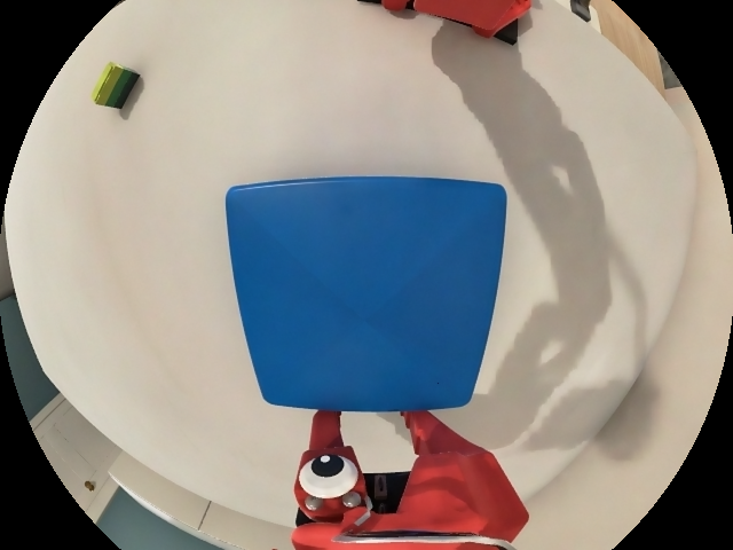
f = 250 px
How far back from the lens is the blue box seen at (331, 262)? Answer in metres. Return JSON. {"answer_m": 0.089}
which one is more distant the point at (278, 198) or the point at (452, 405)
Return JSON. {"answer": "point at (452, 405)"}
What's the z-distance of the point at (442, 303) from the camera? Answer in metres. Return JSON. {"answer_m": 0.093}
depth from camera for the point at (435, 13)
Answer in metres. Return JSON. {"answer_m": 0.068}
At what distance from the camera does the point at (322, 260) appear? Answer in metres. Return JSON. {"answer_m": 0.089}
